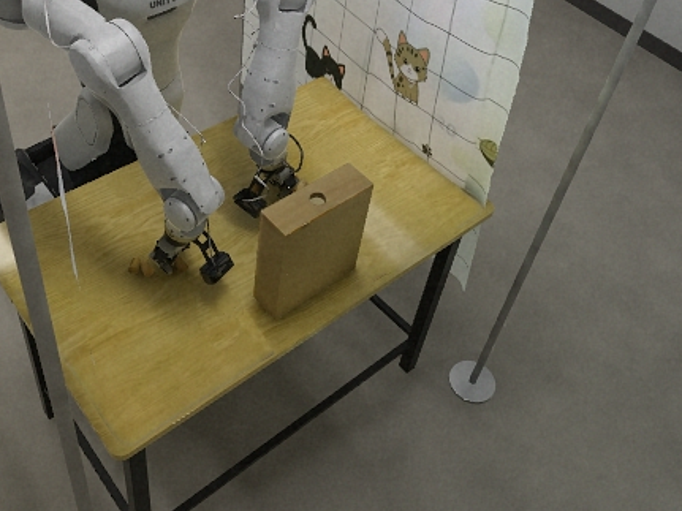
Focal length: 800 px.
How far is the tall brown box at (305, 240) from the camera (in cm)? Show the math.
Actual span ≈ 27.3 cm
Edges: (254, 274), (370, 199)
Apparent span = √((370 - 254)² + (274 - 199)²) = 138 px
Distance from the camera = focal length × actual span / apparent span = 800 × 27.3 / 138 = 158.3 cm
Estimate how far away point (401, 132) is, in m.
2.03
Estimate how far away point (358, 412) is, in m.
2.31
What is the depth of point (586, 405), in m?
2.39
